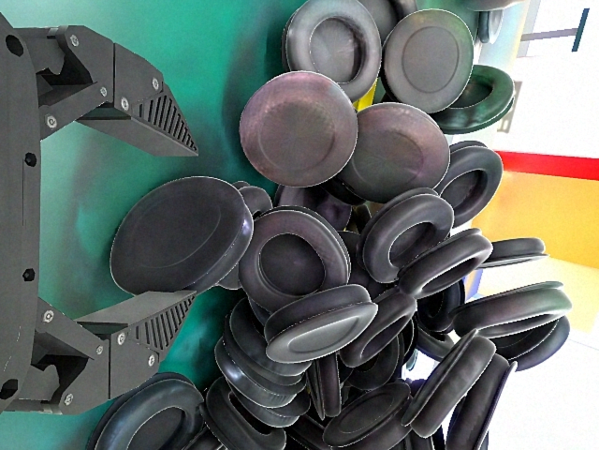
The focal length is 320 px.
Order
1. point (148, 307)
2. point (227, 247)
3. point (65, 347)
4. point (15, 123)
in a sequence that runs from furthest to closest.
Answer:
1. point (227, 247)
2. point (148, 307)
3. point (65, 347)
4. point (15, 123)

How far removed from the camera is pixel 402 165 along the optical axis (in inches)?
10.87

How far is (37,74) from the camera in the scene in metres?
0.095

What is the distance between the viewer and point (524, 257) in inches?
12.90

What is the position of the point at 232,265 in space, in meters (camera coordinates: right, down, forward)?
(-0.042, 0.025, 0.199)

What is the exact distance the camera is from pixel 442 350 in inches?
16.30

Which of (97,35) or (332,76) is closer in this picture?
(97,35)

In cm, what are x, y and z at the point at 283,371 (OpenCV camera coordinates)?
(-1.4, 12.9, 28.1)

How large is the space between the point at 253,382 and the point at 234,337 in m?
0.041

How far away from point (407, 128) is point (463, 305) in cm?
15.3

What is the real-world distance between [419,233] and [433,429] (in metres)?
0.162

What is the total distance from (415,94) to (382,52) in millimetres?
51

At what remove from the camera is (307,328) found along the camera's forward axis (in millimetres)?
224

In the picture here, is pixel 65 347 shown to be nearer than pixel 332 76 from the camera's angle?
Yes

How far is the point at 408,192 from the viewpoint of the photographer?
265 mm

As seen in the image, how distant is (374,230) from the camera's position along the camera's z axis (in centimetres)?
26.5

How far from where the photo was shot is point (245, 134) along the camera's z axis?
0.261m
